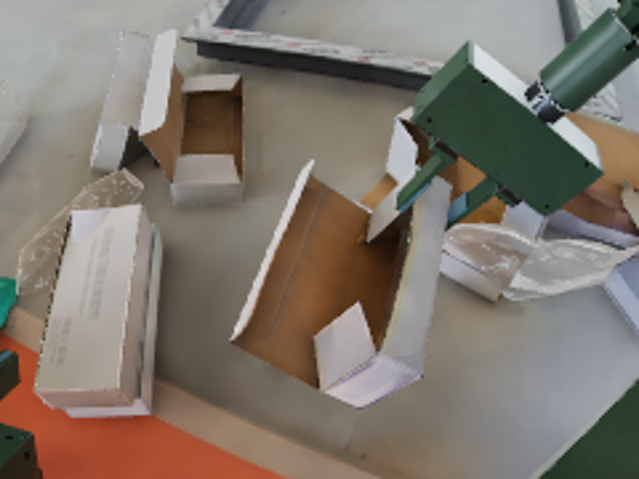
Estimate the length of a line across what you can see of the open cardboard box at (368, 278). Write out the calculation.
Actual size ≈ 14.9 cm
Edges: (273, 239), (433, 306)
Size in pixels = √((433 - 273)² + (306 - 239)²) = 173 px
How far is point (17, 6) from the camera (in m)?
1.04
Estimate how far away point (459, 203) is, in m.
0.55
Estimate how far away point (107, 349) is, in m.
0.52
